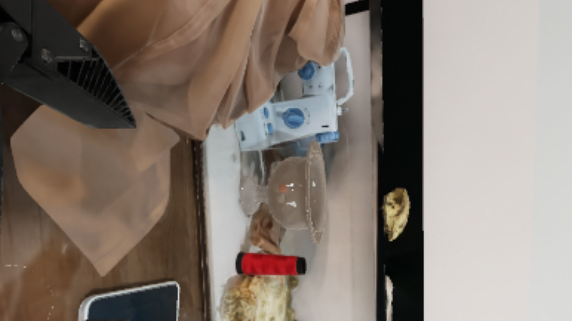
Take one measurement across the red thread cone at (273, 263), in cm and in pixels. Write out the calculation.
Real size ~ 13.2 cm
Endpoints: (235, 263), (306, 263)
Size in pixels = 306 - 235 = 71 px
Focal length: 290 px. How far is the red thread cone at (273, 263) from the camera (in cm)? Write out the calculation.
Depth = focal length * real size / size in pixels = 290 * 13.2 / 71 = 53.9 cm
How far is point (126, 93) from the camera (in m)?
0.31
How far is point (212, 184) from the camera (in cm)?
48.0
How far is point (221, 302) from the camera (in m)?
0.50
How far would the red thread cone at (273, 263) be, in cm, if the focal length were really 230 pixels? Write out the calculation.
Depth = focal length * real size / size in pixels = 230 * 13.2 / 71 = 42.8 cm
